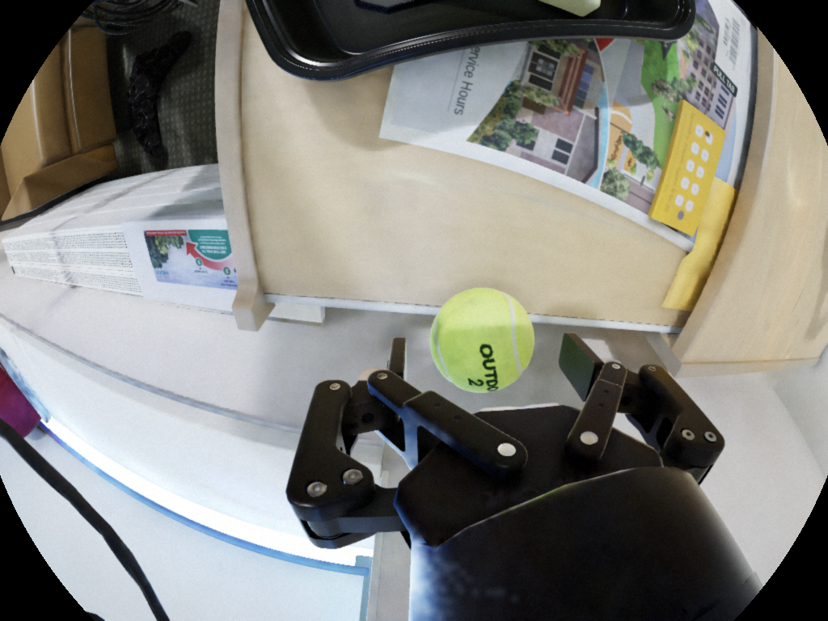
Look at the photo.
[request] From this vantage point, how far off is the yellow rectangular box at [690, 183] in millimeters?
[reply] 137
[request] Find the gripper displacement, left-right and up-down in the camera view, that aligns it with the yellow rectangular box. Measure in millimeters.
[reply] 150 to the right, 110 up
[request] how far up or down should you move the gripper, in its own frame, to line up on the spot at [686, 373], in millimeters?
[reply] 45 down
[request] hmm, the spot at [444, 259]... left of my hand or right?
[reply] left
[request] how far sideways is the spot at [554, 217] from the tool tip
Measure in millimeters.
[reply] 49 to the right
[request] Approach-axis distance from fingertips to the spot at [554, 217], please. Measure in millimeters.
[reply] 30
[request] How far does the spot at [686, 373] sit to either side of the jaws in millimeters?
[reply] 205 to the right
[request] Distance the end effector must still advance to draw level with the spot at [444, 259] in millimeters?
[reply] 39
